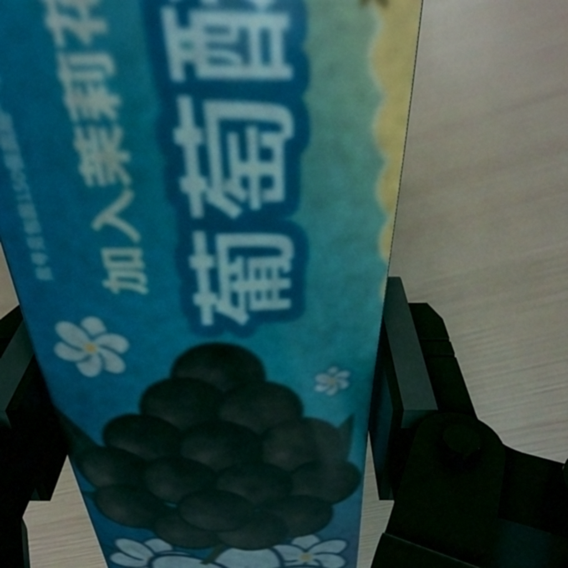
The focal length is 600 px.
[request] How far apart are the spot at pixel x=139, y=141 and the spot at pixel x=257, y=443 in real space, point to point?
[A] 3 cm
[B] 2 cm
[C] 6 cm
[D] 4 cm
[reply] C
[request] Work out how far the spot at pixel x=139, y=141 is from the camera's viewpoint.
[A] 3 cm
[B] 11 cm
[C] 7 cm
[D] 4 cm
[reply] C
[request] From where this photo was taken, how far away is the spot at pixel x=117, y=393?
[A] 3 cm
[B] 6 cm
[C] 10 cm
[reply] C
[request] What is the distance between the camera and the spot at pixel x=106, y=11?
[A] 9 cm
[B] 13 cm
[C] 6 cm
[D] 4 cm
[reply] C
[request] What is the distance between the camera and the spot at pixel x=307, y=206?
[A] 13 cm
[B] 8 cm
[C] 5 cm
[D] 3 cm
[reply] B
